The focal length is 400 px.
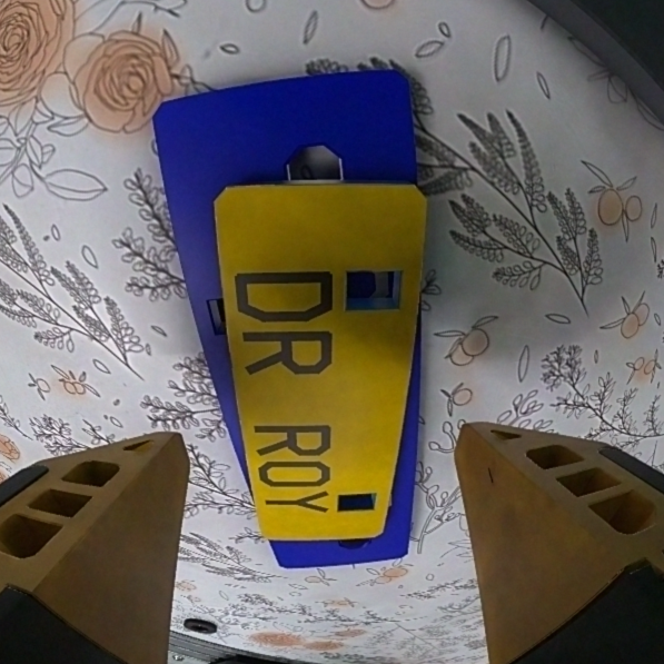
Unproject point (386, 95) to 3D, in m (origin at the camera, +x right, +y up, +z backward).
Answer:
(0.012, 0.050, -0.074)

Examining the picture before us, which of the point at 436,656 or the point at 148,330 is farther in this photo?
the point at 436,656

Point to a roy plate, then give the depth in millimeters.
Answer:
(288, 310), 89 millimeters

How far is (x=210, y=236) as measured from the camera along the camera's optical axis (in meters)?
0.087

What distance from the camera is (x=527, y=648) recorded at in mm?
52

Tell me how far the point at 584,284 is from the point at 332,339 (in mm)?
82

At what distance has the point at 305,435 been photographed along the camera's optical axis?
0.108 m

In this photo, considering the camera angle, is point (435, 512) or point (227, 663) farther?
point (227, 663)

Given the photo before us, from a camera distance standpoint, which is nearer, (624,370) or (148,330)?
(148,330)

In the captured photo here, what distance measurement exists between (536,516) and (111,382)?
122 millimetres

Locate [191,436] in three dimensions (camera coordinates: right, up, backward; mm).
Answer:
(-47, -36, -126)

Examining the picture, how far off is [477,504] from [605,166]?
0.098 meters

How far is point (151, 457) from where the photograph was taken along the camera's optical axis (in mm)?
74

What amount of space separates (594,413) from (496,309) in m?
0.076

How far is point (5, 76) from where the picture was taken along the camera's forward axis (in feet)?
0.216

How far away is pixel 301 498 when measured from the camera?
122 millimetres

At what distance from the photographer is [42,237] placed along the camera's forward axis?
0.090 meters

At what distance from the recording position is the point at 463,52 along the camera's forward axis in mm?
75
